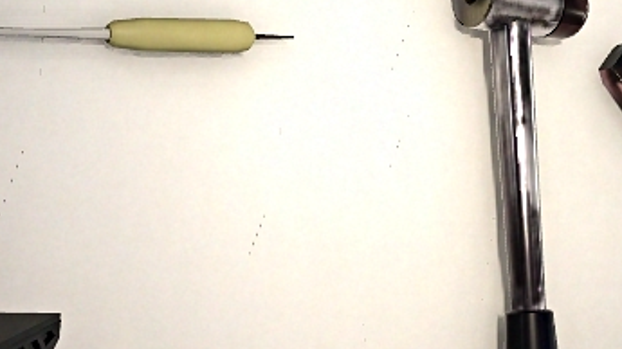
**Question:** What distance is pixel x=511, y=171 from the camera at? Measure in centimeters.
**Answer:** about 43.4 cm

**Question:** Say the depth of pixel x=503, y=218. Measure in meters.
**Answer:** about 0.441 m

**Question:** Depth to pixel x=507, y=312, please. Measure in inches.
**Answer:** about 17.2 in

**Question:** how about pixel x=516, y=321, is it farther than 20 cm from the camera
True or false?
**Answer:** true

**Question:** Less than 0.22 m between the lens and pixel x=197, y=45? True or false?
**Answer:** false

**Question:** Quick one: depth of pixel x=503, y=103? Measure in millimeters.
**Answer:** about 438 mm

